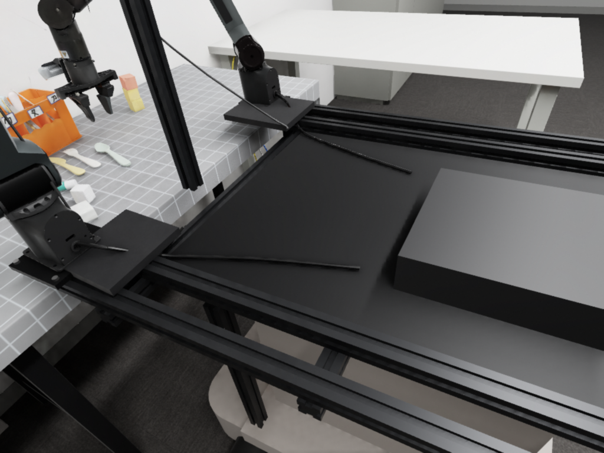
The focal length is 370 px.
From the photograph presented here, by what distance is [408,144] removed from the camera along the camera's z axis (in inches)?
32.43

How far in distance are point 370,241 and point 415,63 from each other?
35.47 inches

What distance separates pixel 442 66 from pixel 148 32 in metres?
0.977

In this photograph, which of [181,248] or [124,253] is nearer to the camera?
[124,253]

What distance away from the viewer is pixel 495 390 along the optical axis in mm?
396

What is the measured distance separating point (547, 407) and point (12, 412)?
5.008ft

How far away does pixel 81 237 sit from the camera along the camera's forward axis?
574 mm

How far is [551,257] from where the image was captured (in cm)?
46.8

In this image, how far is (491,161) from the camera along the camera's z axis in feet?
2.477

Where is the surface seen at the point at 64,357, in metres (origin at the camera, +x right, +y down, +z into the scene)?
(-0.872, 0.480, 1.355)

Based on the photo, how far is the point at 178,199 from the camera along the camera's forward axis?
32.32 inches

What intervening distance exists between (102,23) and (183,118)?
0.780 m

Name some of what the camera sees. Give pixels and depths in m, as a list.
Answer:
- white cube (88, 193): 0.796 m
- green spoon (120, 158): 0.927 m

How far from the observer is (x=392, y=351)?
17.24 inches

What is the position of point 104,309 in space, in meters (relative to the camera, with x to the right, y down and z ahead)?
(-0.294, 0.124, 0.549)

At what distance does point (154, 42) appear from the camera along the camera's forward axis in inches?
23.42

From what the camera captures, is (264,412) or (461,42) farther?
(461,42)

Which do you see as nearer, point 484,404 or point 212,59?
point 484,404
